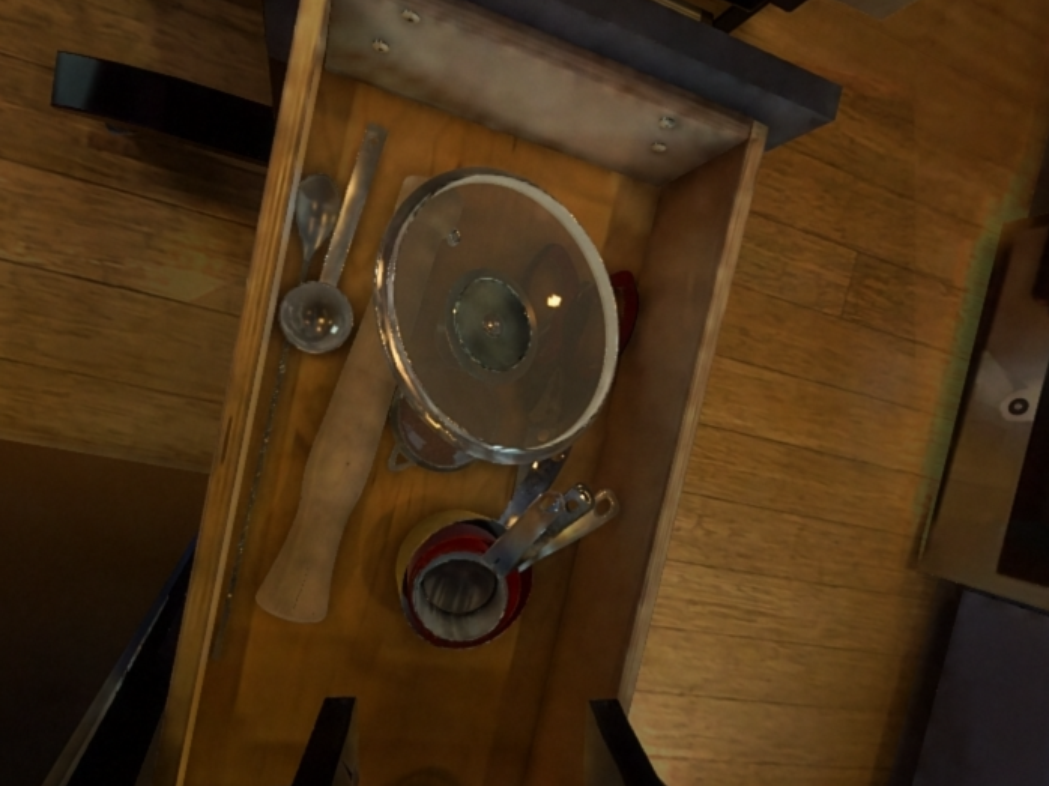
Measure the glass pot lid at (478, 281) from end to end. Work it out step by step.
Real span ≈ 17.0 cm
Edges: (428, 180), (563, 450)
Span in the image = √((563 - 428)² + (450 - 180)²) = 302 px
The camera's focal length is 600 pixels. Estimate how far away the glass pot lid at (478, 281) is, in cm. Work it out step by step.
Depth = focal length × real span / span in the image = 600 × 17.0 / 302 = 33.8 cm
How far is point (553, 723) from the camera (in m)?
0.434
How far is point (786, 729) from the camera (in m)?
1.316
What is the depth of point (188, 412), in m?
0.933
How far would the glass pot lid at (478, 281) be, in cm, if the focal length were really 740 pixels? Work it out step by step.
Depth = focal length × real span / span in the image = 740 × 17.0 / 302 = 41.7 cm
